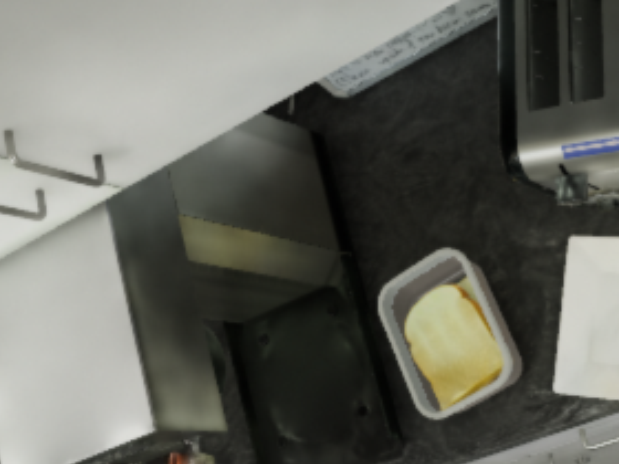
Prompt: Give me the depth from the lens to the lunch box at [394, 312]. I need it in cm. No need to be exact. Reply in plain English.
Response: It's roughly 150 cm from the lens.

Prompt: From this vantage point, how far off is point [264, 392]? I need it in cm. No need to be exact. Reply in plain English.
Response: 164 cm from the camera.

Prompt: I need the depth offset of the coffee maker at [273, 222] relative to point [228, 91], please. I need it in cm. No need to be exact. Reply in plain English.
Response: It's 39 cm farther away.

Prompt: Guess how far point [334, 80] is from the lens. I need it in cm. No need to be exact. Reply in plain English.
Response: Somewhere near 161 cm.

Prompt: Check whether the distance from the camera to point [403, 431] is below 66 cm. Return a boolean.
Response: false

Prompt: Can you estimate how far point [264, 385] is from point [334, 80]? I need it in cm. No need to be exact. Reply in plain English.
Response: Roughly 42 cm in a straight line.

